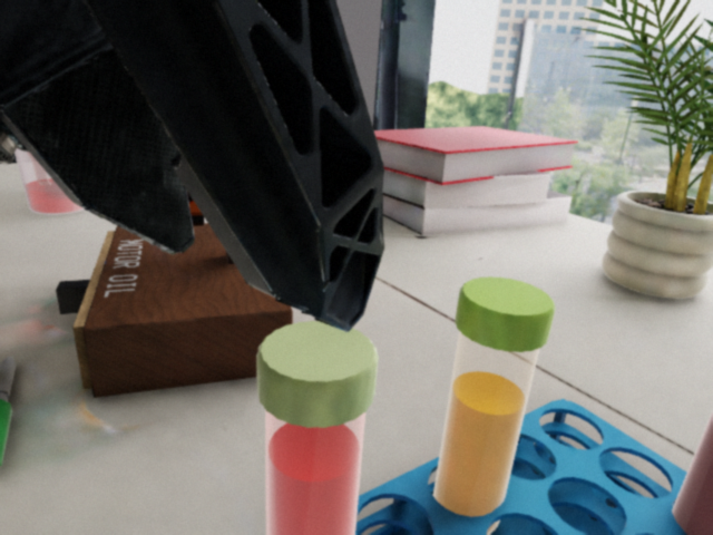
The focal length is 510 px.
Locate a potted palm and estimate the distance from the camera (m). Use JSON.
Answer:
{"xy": [648, 259], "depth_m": 0.470}

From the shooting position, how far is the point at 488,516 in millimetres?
195

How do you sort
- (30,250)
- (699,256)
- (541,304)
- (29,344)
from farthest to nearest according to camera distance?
(30,250)
(699,256)
(29,344)
(541,304)

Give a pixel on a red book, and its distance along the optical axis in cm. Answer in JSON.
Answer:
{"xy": [397, 151], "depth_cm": 61.2}

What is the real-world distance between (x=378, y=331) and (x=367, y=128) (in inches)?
12.93

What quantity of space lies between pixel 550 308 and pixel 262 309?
0.188 metres

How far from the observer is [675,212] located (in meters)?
0.453

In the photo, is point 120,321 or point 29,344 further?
point 29,344

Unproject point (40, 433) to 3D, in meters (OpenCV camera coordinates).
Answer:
(-0.166, 0.087, 0.267)

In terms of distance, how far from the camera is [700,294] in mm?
495

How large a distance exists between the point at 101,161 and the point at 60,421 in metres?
0.222

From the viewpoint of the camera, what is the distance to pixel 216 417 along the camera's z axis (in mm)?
287

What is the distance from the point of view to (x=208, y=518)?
0.225 metres

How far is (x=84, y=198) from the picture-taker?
113 millimetres

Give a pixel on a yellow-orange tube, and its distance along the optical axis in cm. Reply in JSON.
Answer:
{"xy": [476, 450], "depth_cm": 18.6}

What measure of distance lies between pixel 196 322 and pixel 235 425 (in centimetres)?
6.3

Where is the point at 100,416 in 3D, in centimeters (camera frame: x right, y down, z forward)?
(-14.1, 8.2, 28.2)

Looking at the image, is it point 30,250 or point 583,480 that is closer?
point 583,480

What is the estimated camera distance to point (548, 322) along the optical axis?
0.553 feet

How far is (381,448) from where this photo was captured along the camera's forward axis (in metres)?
0.273
